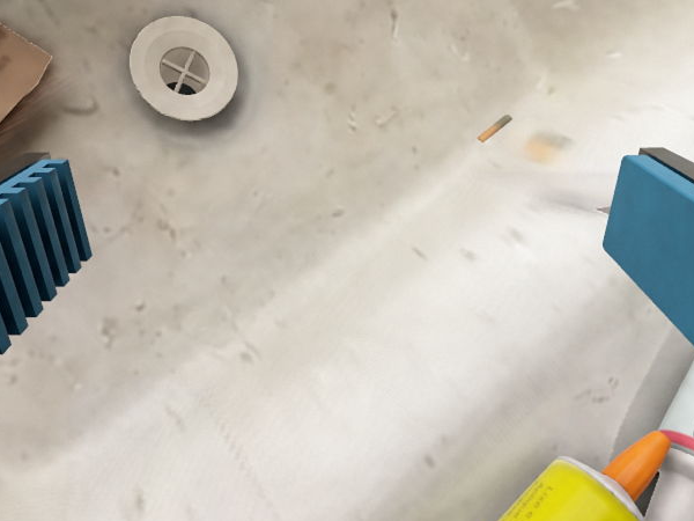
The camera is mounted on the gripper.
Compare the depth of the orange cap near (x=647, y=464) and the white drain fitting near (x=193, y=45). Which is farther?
the white drain fitting

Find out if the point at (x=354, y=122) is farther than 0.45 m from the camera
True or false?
false

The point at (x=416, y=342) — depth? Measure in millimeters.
approximately 220 mm

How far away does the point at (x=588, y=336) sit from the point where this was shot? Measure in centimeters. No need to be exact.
approximately 20 cm

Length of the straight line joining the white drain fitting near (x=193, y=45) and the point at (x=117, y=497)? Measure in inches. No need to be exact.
approximately 8 in

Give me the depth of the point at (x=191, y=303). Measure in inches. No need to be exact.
approximately 11 in

